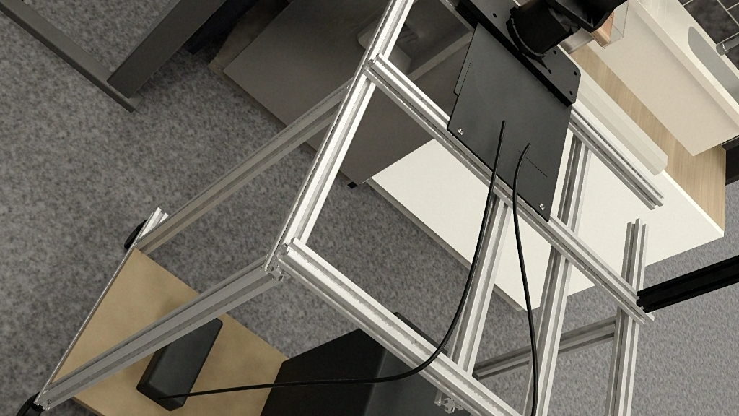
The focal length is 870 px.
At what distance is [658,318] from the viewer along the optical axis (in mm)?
2213

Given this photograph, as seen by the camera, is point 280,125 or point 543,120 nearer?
point 543,120

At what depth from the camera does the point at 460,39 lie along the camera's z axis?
4.310 ft

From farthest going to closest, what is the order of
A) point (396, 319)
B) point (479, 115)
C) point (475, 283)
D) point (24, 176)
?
point (24, 176), point (479, 115), point (475, 283), point (396, 319)

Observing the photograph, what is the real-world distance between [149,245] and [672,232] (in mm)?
909

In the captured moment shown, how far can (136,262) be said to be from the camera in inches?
47.21

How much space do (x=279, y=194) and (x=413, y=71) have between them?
33.8 cm

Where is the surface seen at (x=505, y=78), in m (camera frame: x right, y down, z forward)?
(0.158, -0.150, 1.007)

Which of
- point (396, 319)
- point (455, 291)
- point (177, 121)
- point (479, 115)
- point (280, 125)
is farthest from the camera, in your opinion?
point (455, 291)

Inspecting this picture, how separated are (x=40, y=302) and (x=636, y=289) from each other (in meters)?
0.787

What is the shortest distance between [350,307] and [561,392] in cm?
123.0

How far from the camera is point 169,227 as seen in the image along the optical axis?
1163mm

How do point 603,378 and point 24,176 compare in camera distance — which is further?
point 603,378

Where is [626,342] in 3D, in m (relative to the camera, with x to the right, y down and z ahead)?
(0.299, 0.156, 1.008)

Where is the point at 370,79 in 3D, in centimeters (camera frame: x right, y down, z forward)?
(0.1, -13.1, 88.2)

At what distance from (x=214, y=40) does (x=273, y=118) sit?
0.578 ft

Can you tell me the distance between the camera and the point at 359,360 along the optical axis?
1110mm

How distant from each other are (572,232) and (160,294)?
57.2 centimetres

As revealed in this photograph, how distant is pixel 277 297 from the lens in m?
1.448

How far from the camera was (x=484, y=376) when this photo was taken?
3.945 feet

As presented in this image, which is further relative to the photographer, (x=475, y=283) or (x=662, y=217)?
(x=662, y=217)

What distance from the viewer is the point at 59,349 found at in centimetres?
117.5

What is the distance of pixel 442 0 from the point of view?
1.022 m
